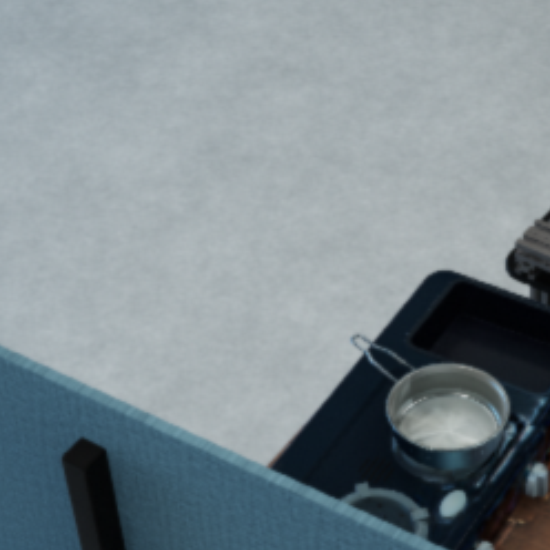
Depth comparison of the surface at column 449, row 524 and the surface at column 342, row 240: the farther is the surface at column 342, row 240.
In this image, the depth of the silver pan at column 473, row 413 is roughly 1.45 m.
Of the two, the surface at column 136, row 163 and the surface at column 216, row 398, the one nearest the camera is the surface at column 216, row 398.
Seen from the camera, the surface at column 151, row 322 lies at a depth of 2.64 m.
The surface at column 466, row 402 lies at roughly 1.46 m from the camera.
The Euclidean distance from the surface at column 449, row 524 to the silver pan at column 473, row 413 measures 0.11 m.
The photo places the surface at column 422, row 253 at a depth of 2.72 m.
